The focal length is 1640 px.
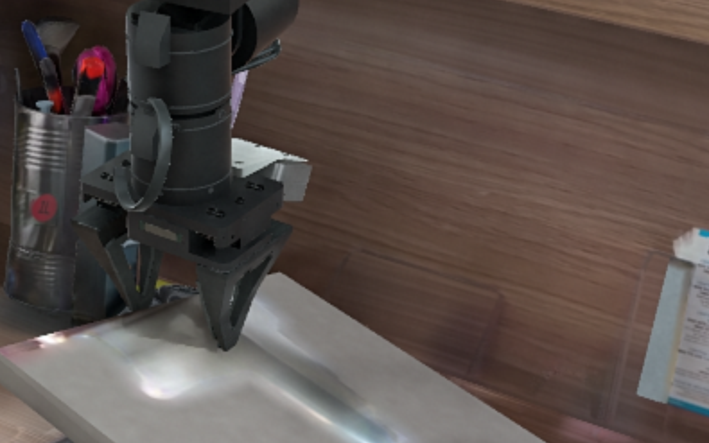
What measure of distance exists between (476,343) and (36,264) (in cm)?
33.5

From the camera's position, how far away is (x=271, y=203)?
0.927 m

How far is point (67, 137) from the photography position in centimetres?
120.0

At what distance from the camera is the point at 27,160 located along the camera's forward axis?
3.982 feet

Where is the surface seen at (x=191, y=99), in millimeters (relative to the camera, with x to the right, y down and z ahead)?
(-88, -66, 878)

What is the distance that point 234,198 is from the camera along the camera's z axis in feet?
3.017

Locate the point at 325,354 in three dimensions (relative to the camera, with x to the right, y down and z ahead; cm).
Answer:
(-1.8, 8.1, 100.3)

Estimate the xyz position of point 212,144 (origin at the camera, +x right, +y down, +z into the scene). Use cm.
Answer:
(-7.8, -4.3, 89.9)

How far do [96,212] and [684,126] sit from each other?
39.7 centimetres

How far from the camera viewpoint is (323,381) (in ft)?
3.185

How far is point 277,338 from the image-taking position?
1003mm

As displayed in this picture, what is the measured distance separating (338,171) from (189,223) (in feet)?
1.122

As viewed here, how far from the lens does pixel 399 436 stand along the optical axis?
0.938m

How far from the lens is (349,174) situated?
4.018ft

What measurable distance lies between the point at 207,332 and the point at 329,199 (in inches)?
10.94

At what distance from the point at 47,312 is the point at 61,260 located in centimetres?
4.1

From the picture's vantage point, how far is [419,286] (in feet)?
3.975
